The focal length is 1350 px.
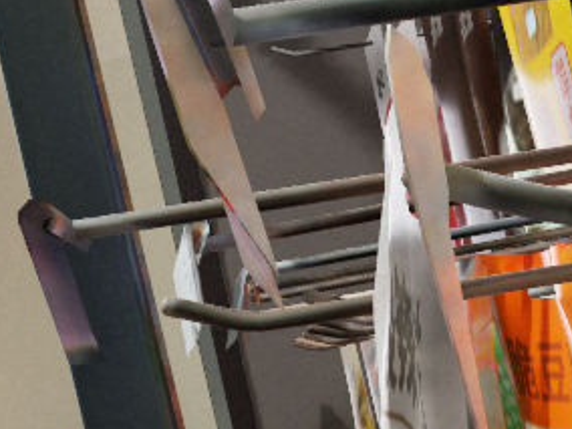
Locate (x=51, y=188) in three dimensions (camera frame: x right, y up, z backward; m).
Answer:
(-0.075, 0.008, -0.447)

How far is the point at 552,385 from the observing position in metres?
0.492

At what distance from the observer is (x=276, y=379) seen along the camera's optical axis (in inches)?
65.46

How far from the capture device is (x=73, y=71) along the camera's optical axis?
45.1cm

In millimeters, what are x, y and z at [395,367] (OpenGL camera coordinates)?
(20, -27, -240)

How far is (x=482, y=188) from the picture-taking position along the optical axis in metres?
0.199

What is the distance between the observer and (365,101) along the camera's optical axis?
67.08 inches

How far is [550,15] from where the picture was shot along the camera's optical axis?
2.276ft

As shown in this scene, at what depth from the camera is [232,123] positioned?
1698 millimetres

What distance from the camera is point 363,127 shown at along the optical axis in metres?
1.700

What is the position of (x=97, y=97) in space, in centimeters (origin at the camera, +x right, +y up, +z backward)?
(-6.1, 3.8, -45.1)

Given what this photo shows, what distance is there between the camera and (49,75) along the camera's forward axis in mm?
451
